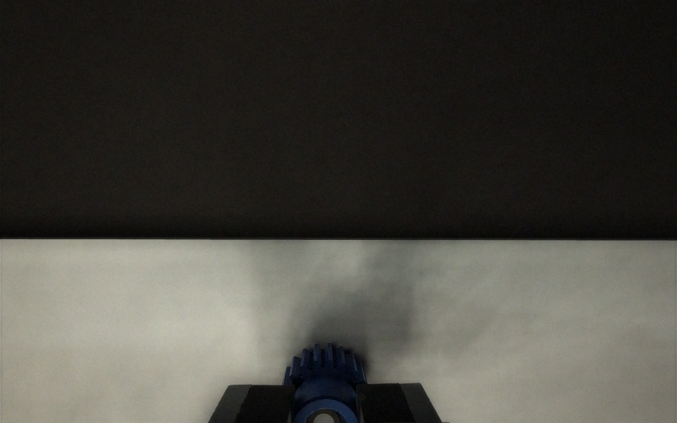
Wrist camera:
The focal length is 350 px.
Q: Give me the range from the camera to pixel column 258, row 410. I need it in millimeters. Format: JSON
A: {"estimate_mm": 68}
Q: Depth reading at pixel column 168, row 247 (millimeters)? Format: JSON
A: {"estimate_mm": 93}
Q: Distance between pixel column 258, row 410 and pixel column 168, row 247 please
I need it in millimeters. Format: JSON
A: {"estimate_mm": 48}
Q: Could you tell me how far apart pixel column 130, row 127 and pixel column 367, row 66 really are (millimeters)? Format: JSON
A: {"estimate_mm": 68}
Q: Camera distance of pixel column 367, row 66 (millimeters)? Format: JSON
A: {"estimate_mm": 100}
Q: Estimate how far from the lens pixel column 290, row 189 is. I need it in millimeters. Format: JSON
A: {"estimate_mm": 100}
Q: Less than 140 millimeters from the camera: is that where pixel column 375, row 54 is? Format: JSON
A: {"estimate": true}
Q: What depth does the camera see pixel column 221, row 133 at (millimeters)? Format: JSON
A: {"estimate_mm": 99}
